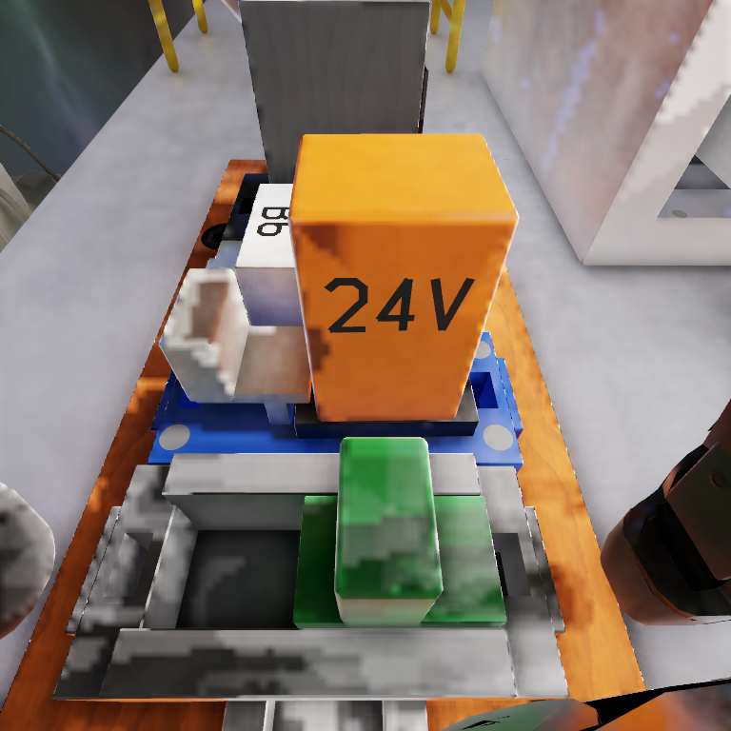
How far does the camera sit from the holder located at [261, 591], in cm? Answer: The depth is 8.2 cm.
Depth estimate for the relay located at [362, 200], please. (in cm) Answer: It's about 5.0 cm away.
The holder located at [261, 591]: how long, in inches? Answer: It measures roughly 3.0 in.
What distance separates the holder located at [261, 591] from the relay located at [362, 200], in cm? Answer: I'd say 7.3 cm.
